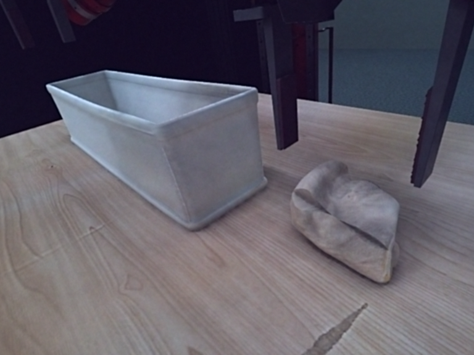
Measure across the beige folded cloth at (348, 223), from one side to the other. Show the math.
Physical size: about 6.2 cm
Edges: (329, 254), (375, 183)
Apparent size = sqrt((375 - 329)^2 + (254 - 183)^2) = 85 px
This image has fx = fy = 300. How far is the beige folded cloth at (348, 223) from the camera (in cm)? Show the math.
Distance = focal length * physical size / apparent size = 300 * 6.2 / 85 = 21.9 cm
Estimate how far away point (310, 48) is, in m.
0.688
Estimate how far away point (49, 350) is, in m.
0.185
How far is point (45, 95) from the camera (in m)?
1.493
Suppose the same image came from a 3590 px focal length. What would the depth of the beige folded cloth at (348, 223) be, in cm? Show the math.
Distance = focal length * physical size / apparent size = 3590 * 6.2 / 85 = 261.9 cm
